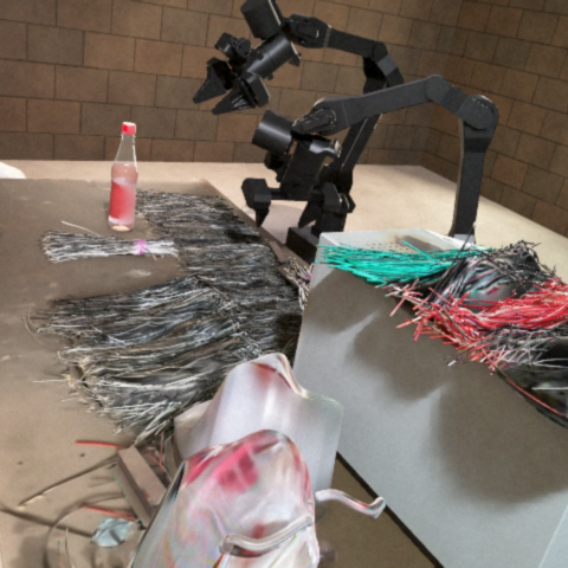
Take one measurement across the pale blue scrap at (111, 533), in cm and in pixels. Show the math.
Real size: about 3.6 cm
Edge pixels: (93, 533), (132, 533)
Size in the image = 132 - 93 = 39 px
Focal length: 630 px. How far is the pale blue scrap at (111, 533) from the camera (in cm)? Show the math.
Distance from the camera = focal length * real size / size in the image = 630 * 3.6 / 39 = 58.2 cm
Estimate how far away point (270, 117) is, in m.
1.083
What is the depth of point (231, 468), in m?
0.555
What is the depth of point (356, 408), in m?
0.725
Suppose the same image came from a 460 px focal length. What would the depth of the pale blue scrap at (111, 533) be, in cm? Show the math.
Distance from the camera = focal length * real size / size in the image = 460 * 3.6 / 39 = 42.5 cm
